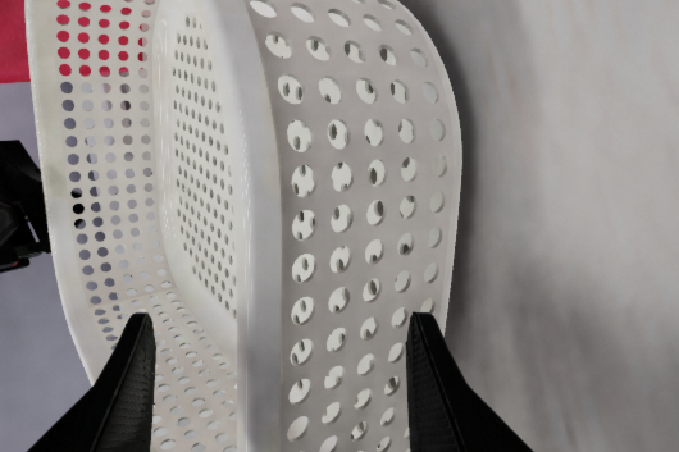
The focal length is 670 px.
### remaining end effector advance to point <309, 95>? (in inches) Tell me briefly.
Still 1.3 inches.

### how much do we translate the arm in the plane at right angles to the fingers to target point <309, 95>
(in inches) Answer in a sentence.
Translate 0.3 inches to the right and 2.2 inches up.

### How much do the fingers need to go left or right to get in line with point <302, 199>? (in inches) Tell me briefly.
Should be 0.2 inches to the right.

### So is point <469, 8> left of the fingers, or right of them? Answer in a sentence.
Pretty sure it's right.

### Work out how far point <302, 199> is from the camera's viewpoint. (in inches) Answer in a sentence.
The depth is 6.5 inches.

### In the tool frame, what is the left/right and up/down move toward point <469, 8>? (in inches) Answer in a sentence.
The alignment correction needed for point <469, 8> in the gripper's frame is 2.2 inches to the right and 2.7 inches up.

